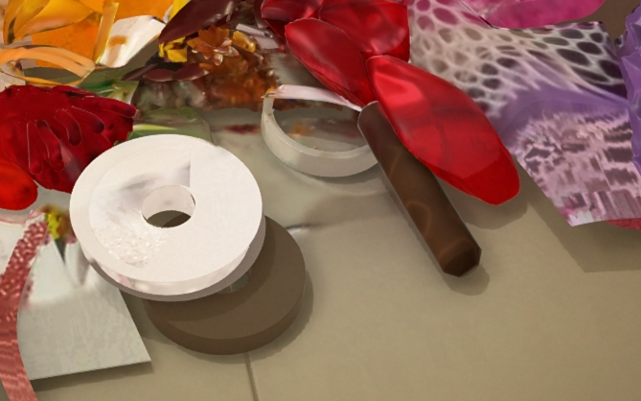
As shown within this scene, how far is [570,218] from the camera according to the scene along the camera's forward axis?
0.901 m

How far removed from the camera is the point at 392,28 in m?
0.981

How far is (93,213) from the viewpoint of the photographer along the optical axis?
86.8cm

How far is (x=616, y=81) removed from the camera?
38.20 inches

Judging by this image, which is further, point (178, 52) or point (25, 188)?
point (178, 52)

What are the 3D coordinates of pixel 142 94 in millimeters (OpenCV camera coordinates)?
(-117, -70, 964)

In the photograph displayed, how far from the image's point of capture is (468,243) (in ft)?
2.929

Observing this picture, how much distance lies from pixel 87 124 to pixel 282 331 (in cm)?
17.8

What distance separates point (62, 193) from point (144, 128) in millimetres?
75

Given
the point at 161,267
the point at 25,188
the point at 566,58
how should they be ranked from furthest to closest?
the point at 566,58
the point at 25,188
the point at 161,267

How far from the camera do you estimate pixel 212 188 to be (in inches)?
34.81

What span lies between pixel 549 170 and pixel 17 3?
37.5 cm

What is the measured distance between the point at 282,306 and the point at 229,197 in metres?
0.073

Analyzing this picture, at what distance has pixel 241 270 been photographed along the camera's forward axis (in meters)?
0.877

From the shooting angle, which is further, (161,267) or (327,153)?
(327,153)

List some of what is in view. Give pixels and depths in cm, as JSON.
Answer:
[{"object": "red satin bow", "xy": [354, 64], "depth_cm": 95.2}, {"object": "ribbon spool", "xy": [215, 256], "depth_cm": 85.3}, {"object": "red artificial flower", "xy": [34, 134], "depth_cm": 89.9}, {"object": "tape roll", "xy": [295, 159], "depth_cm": 95.1}]

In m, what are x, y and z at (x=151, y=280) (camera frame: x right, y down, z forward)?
(-0.097, 0.046, 0.841)

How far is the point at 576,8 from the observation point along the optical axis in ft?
3.283
